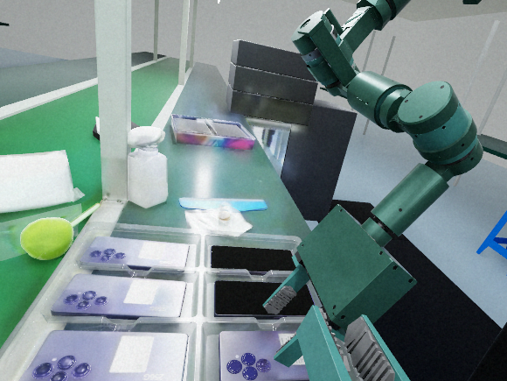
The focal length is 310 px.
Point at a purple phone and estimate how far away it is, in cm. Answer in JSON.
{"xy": [72, 368], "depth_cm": 34.5}
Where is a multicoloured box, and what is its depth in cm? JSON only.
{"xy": [225, 141], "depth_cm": 126.3}
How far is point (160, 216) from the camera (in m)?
0.693
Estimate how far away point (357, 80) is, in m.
0.459
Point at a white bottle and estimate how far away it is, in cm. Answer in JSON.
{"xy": [147, 194], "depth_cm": 69.6}
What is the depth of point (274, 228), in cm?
74.9
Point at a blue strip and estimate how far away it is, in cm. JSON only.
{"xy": [260, 205], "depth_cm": 84.0}
